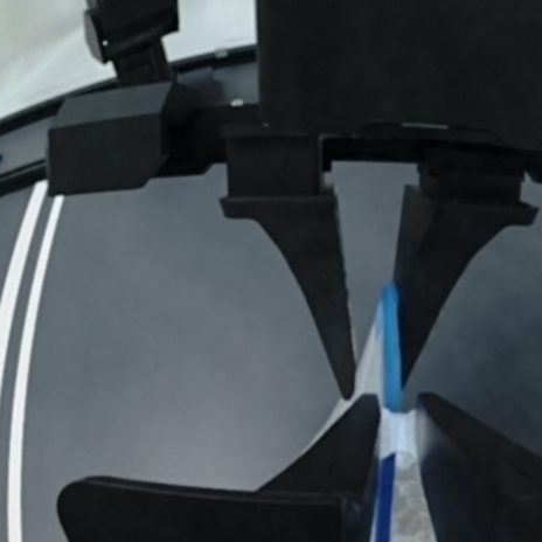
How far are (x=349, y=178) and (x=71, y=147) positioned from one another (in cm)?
31.0

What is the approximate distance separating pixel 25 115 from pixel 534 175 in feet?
2.091

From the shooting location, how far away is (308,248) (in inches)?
4.78

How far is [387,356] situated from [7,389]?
315 millimetres

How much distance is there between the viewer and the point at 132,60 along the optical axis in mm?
400

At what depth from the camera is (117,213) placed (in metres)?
0.410

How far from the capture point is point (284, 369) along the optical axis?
287mm

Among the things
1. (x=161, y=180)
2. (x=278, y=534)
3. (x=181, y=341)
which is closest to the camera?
(x=278, y=534)

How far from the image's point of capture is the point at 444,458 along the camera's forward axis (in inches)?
2.93

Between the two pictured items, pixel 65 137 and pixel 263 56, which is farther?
pixel 65 137

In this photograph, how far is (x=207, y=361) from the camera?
0.299 m

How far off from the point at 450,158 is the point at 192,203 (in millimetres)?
309

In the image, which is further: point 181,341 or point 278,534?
point 181,341

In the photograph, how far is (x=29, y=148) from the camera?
1.734 feet

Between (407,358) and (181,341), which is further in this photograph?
(181,341)

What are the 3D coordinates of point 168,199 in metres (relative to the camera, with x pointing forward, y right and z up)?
(0.409, -0.094, 0.066)

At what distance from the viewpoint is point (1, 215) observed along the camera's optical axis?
17.70 inches

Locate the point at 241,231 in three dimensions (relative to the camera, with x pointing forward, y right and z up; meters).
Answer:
(0.368, -0.024, 0.032)

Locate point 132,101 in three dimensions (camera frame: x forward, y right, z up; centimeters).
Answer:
(10.9, -3.6, 4.3)

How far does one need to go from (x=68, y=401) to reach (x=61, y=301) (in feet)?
0.303

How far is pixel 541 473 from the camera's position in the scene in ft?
0.175

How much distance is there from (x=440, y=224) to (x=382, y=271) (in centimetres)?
22.1

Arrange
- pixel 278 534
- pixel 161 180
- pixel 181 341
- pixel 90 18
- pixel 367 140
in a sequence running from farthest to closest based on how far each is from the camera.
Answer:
1. pixel 161 180
2. pixel 90 18
3. pixel 181 341
4. pixel 367 140
5. pixel 278 534
